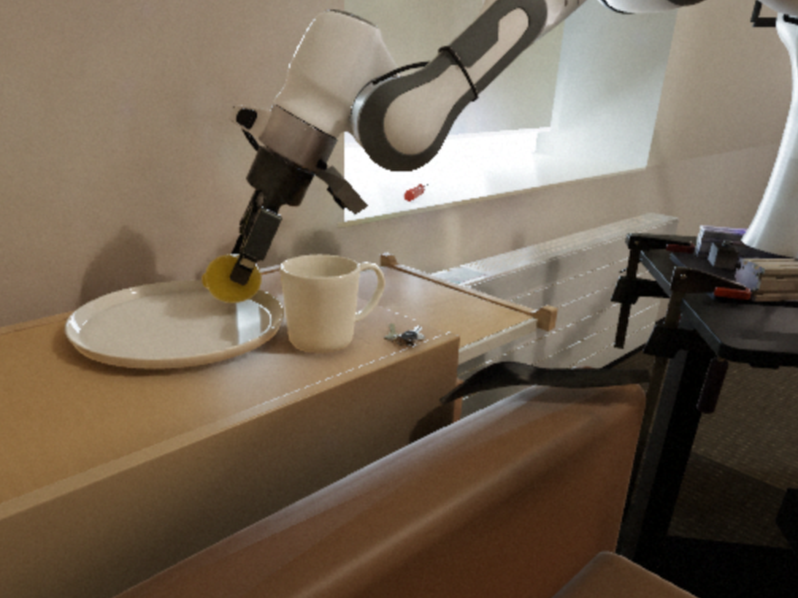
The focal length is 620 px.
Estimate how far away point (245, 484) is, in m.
0.62
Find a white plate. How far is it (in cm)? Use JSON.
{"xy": [141, 338], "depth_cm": 74.3}
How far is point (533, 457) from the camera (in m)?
0.63
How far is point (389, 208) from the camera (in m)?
1.36
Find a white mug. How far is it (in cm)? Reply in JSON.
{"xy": [311, 289], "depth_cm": 69.2}
